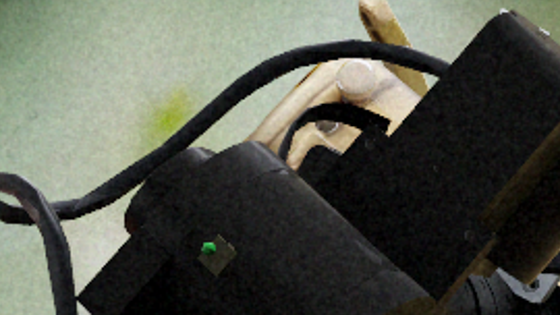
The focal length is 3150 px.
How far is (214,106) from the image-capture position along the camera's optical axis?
102.2 cm

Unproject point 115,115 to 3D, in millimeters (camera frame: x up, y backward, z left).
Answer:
(20, -1477, 77)

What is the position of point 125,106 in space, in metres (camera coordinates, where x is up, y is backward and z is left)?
(0.024, -1.479, 0.072)

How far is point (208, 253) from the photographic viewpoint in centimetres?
83.6

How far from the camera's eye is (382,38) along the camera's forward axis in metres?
1.269

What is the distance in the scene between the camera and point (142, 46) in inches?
58.83

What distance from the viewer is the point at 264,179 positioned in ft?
2.789

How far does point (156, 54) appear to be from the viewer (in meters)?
1.492

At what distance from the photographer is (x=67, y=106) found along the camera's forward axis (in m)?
1.479

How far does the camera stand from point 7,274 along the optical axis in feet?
4.719

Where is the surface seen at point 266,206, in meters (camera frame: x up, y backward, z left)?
(-0.013, -0.843, 0.004)

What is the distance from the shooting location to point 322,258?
2.741 ft
